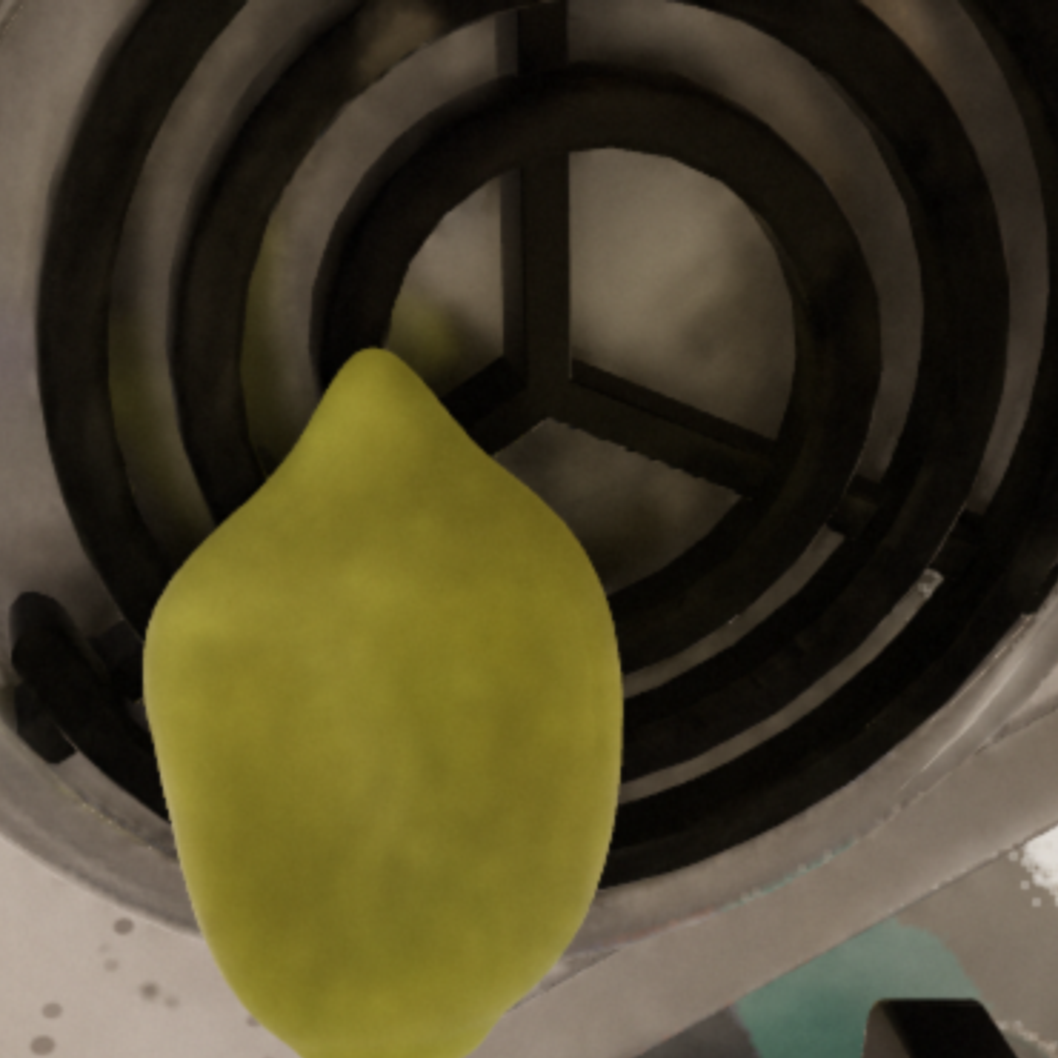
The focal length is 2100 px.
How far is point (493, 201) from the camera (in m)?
0.18
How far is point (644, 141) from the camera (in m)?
0.17
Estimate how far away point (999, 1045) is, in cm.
13.3
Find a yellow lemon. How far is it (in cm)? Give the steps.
Pixel: (350, 713)
Opposite edges: (201, 931), (571, 532)
Size in the image = √((571 - 201)² + (931 - 532)²) = 544 px
Real size ≈ 4.2 cm
Distance from the camera = focal length · real size / size in the image = 2100 · 4.2 / 544 = 16.2 cm
